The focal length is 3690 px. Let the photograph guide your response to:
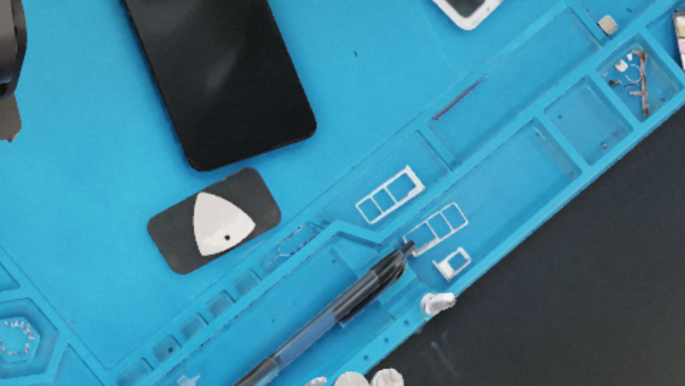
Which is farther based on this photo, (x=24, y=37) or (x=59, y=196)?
(x=59, y=196)

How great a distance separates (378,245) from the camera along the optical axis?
76.87 inches

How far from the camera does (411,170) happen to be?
6.454 ft

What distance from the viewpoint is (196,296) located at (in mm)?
1918

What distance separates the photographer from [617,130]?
2010mm

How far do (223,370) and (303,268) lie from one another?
2.84 inches

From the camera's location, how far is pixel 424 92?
1986mm

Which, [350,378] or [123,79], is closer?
[350,378]

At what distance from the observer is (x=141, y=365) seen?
6.233 ft

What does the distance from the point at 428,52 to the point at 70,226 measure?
22.5 cm

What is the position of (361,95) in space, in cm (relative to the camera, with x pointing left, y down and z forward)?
(-1.0, -5.2, 197.5)

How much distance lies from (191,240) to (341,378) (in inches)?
6.53

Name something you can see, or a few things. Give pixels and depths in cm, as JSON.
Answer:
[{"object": "black smartphone", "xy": [251, 95], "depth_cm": 194.9}, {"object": "prying card", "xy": [177, 252], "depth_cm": 192.0}, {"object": "white prying pick", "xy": [209, 212], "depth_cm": 192.9}]

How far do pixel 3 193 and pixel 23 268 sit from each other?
0.041 meters

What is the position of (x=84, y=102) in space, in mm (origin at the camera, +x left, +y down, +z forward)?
(135, -47, 1932)

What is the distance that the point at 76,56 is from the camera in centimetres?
193.8

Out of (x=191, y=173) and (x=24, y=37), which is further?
(x=191, y=173)

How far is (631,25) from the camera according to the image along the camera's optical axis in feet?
6.628
